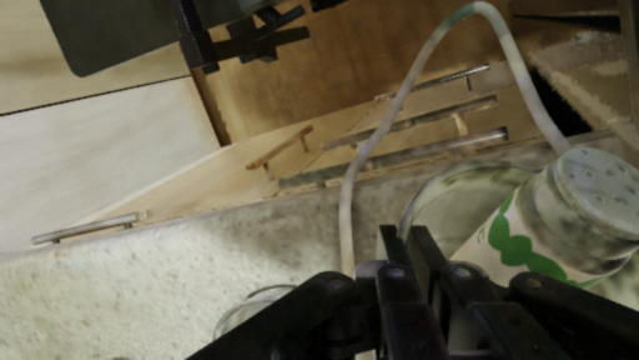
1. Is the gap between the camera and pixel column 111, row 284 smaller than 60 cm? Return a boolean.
True
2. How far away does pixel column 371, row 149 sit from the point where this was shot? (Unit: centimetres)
27.8 cm
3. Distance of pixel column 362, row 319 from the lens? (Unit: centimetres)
11.7 cm
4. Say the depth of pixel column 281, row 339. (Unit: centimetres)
9.6 cm
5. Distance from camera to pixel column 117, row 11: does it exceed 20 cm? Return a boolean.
True
